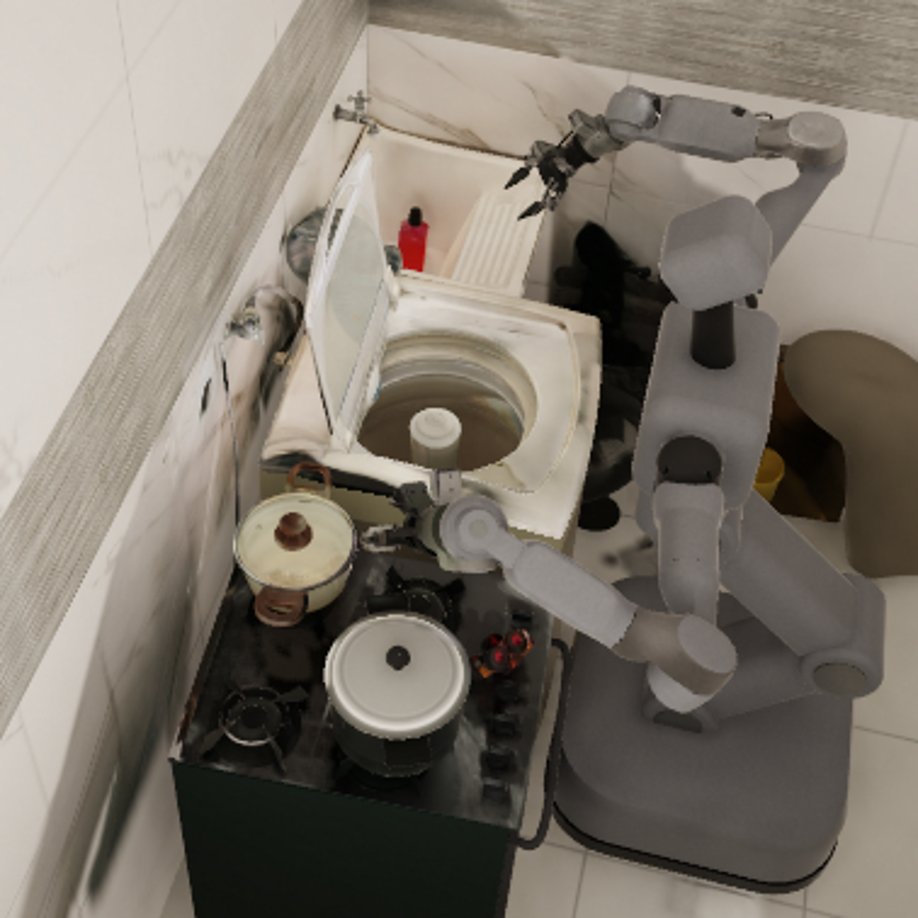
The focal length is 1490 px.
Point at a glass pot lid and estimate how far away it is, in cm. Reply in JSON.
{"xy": [312, 550], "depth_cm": 245.6}
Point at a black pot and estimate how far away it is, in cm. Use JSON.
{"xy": [438, 741], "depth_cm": 224.5}
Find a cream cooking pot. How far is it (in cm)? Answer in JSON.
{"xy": [326, 593], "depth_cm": 246.1}
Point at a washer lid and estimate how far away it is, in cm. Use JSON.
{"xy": [350, 273], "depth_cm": 270.0}
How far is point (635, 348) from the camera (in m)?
3.443
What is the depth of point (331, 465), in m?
2.660
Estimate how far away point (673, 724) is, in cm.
300.6
